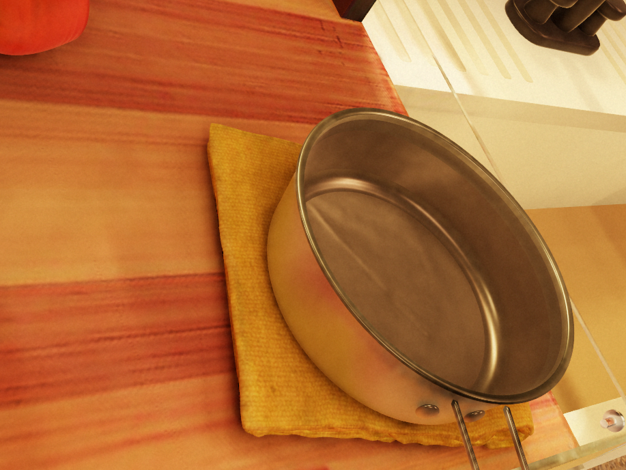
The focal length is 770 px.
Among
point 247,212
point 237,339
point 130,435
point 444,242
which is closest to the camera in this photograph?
point 130,435

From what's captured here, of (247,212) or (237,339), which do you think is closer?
(237,339)

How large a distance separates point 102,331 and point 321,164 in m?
0.087

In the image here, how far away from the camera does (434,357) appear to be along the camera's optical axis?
9.12 inches

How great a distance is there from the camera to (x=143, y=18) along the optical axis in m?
0.264

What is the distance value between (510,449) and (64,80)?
176 millimetres

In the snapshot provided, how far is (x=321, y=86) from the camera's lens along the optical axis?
0.298 meters

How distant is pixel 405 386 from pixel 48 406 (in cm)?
8.4

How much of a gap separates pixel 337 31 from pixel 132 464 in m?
0.210

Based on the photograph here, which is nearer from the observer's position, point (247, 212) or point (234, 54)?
point (247, 212)

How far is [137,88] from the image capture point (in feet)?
0.800

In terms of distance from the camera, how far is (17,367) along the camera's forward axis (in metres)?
0.174

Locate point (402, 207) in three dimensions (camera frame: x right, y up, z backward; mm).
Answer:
(31, 9, -264)

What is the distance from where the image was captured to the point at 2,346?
17.5 cm

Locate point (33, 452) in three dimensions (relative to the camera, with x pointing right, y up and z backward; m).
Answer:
(-0.060, -0.046, -0.166)

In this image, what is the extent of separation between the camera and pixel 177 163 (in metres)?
0.235

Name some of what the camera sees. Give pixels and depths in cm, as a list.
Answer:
- silver metal saucepan (413, 297): 24.2 cm

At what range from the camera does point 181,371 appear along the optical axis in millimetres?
196
